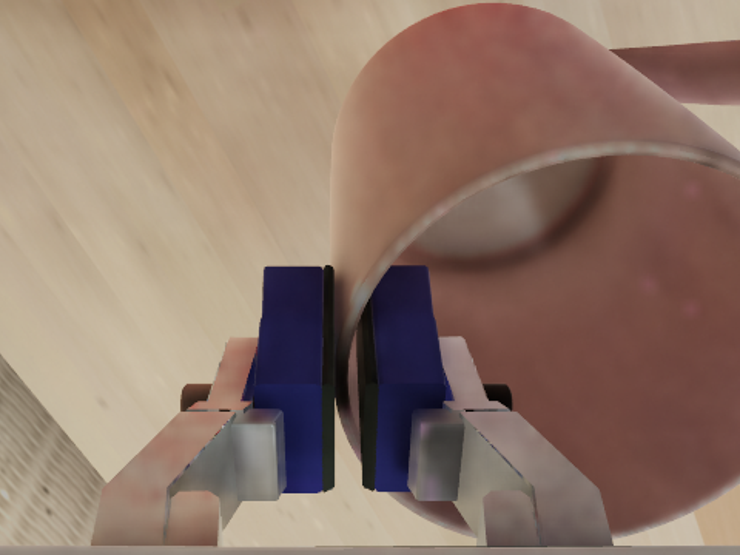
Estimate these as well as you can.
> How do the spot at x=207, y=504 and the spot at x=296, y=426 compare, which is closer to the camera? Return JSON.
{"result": "spot at x=207, y=504"}
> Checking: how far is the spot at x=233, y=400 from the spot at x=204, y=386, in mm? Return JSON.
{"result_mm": 12}
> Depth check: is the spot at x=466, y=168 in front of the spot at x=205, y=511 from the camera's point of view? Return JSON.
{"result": false}
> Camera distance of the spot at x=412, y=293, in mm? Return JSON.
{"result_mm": 127}
